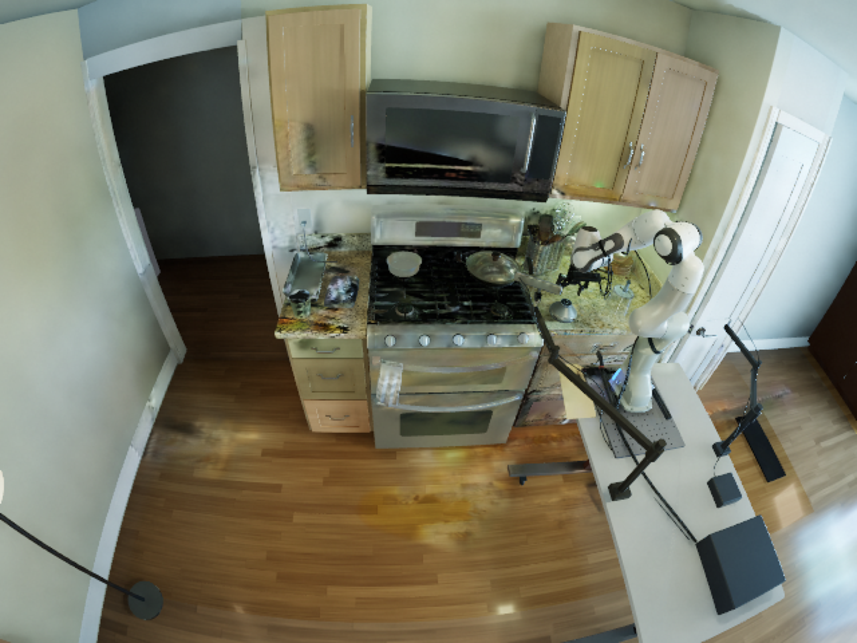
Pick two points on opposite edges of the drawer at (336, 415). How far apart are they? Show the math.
True span ≈ 32.8 cm
Opposite edges: (307, 415), (368, 415)
Span in pixels = 368 - 307 = 61 px
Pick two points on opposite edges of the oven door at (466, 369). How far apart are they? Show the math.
True span ≈ 75.3 cm
Opposite edges: (369, 371), (534, 369)
Span in pixels = sqrt((534 - 369)^2 + (371 - 369)^2) = 165 px
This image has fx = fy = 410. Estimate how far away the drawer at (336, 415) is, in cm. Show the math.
Distance from the camera = focal length * true span / span in pixels = 410 * 32.8 / 61 = 220.5 cm
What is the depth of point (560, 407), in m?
2.234
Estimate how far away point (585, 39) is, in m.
1.236
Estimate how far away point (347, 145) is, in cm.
149.0
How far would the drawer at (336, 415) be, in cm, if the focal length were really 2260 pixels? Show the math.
Distance from the camera = focal length * true span / span in pixels = 2260 * 32.8 / 61 = 1215.2 cm
